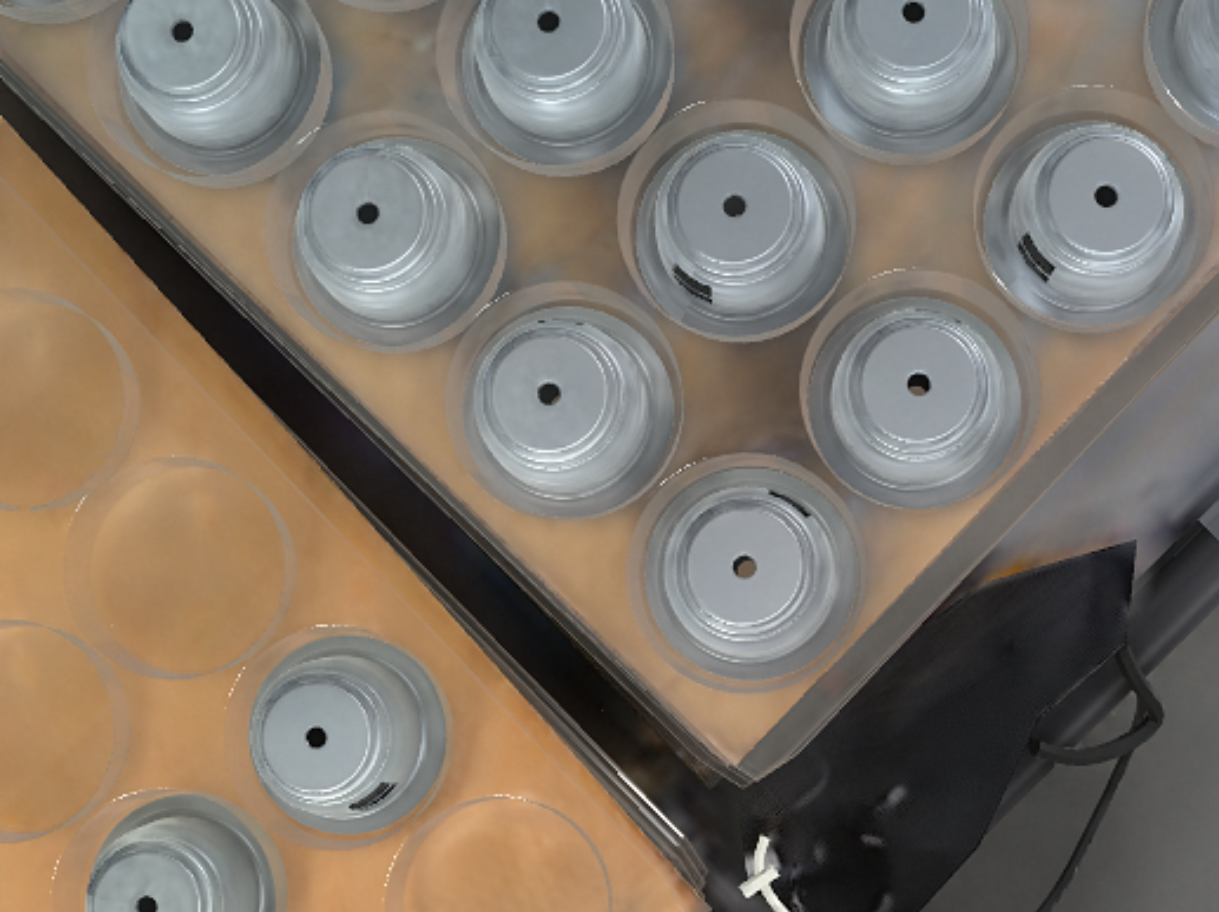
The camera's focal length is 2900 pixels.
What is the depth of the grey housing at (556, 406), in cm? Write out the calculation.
Physical span ≈ 9.1 cm
Edges: (474, 365), (662, 459)
Apparent span = √((662 - 474)² + (459 - 365)²) = 210 px
Depth = focal length · physical span / apparent span = 2900 · 9.1 / 210 = 125.7 cm
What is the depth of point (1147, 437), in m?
1.59
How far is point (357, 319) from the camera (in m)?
1.25
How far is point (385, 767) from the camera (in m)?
1.27
